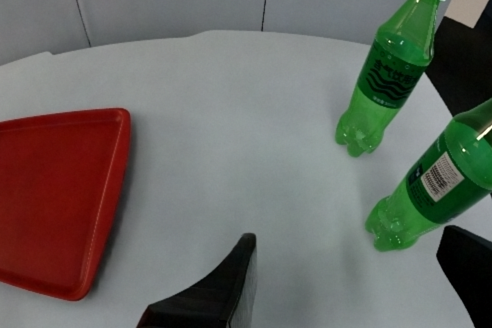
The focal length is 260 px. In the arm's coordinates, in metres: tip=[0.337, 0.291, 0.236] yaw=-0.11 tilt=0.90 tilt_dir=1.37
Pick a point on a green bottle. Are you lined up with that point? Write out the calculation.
Green bottle: pixel (488, 142)
Spot straight below the gripper: (299, 288)
Gap right in the picture ≈ 0.088 m
Gap up in the picture ≈ 0.050 m
Picture right, in the arm's axes = (cos(yaw), sin(yaw)) = (cos(-0.11), sin(-0.11)) = (0.994, -0.110)
Picture up, in the arm's axes = (-sin(yaw), cos(yaw)) = (0.110, 0.994)
Move = gap right × picture right + gap up × picture up = 0.088 × (0.994, -0.110) + 0.050 × (0.110, 0.994) = (0.093, 0.040) m
Target = tip + move = (0.337, 0.291) + (0.093, 0.040) = (0.430, 0.331) m
Distance to move = √(0.093² + 0.040²) = 0.101 m
Lined up (within 0.02 m)? 0.101 ≥ 0.02, so no
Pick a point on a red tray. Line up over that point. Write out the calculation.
Red tray: pixel (64, 221)
Spot straight below the gripper: (299, 288)
Gap right in the picture ≈ -0.277 m
Gap up in the picture ≈ 0.045 m
Picture right, in the arm's axes = (cos(yaw), sin(yaw)) = (cos(-0.11), sin(-0.11)) = (0.994, -0.110)
Picture up, in the arm's axes = (-sin(yaw), cos(yaw)) = (0.110, 0.994)
Move = gap right × picture right + gap up × picture up = -0.277 × (0.994, -0.110) + 0.045 × (0.110, 0.994) = (-0.270, 0.075) m
Target = tip + move = (0.337, 0.291) + (-0.270, 0.075) = (0.067, 0.366) m
Distance to move = √((-0.270)² + 0.075²) = 0.280 m
Lined up before moving (within 0.02 m)? 0.280 ≥ 0.02, so no
